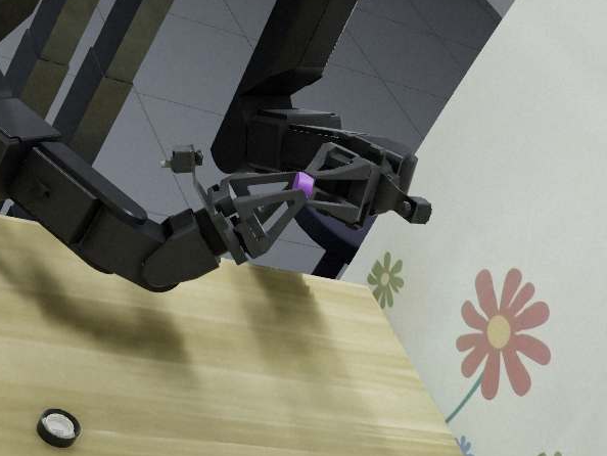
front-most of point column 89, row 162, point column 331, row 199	point column 331, row 199
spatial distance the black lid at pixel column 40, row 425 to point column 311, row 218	1.37 meters
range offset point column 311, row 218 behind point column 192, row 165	1.24 meters
